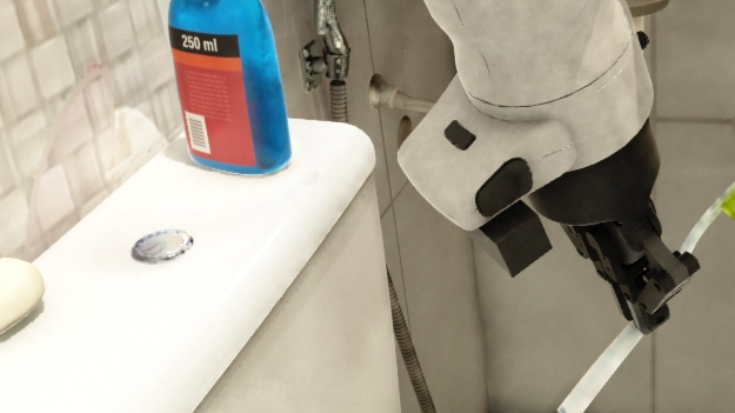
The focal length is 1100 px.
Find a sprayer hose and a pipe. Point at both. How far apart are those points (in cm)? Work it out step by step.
Sprayer hose: at (419, 390), depth ~ 116.2 cm
Pipe: at (383, 95), depth ~ 113.3 cm
Difference across the image ~ 30.9 cm
Depth difference = 116.2 - 113.3 = 2.9 cm
Straight-line distance = sqrt(difference across the image**2 + depth difference**2) = sqrt(30.9**2 + 2.9**2) = 31.0 cm
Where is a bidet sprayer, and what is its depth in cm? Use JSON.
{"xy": [333, 37], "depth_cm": 96.1}
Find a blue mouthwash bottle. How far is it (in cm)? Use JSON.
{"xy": [222, 124], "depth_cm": 70.1}
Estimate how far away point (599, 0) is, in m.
0.49
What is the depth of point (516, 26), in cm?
47.5
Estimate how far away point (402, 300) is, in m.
1.26
